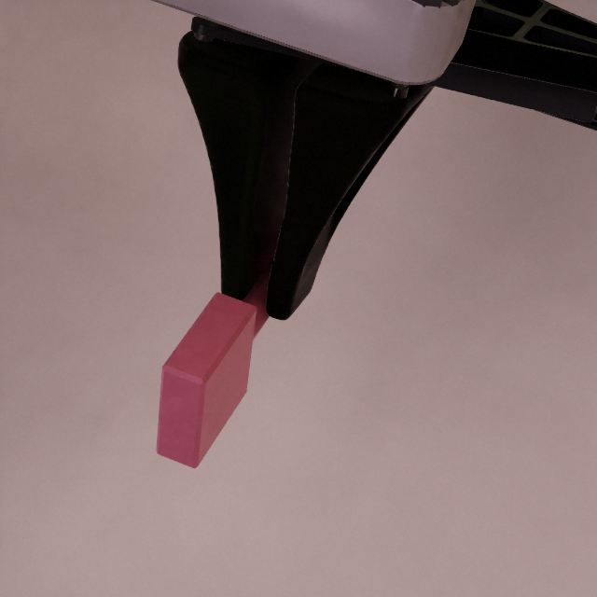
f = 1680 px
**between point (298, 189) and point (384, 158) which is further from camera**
point (384, 158)

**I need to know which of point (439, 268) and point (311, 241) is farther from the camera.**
point (439, 268)

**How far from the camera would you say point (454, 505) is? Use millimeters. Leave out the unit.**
548

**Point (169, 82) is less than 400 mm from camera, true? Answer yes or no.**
No

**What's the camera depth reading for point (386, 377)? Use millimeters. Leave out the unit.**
579

